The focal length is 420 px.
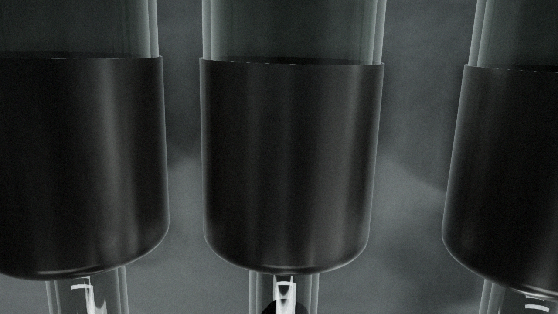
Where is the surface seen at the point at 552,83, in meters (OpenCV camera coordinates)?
(0.062, -0.017, 0.095)

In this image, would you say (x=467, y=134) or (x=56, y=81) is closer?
(x=56, y=81)

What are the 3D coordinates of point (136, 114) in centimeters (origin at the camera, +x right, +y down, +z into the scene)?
(-3.7, -1.1, 11.0)

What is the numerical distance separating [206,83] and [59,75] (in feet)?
0.114

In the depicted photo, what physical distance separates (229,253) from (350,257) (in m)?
0.034

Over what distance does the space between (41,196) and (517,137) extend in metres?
0.116

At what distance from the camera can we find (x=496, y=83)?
10.5 centimetres

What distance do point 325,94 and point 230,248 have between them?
0.162ft

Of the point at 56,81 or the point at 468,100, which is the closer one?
the point at 56,81

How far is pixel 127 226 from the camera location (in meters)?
0.114

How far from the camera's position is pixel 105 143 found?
0.344ft

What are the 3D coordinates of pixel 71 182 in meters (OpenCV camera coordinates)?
(-0.051, 0.006, 0.103)

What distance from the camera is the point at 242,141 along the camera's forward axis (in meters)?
0.106

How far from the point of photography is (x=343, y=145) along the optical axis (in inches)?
4.21

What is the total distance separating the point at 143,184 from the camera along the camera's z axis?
11.6 cm

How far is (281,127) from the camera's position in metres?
0.102

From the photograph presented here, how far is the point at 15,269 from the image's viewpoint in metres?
0.107

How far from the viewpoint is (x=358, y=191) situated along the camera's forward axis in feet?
0.377

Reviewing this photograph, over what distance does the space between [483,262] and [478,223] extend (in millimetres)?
11
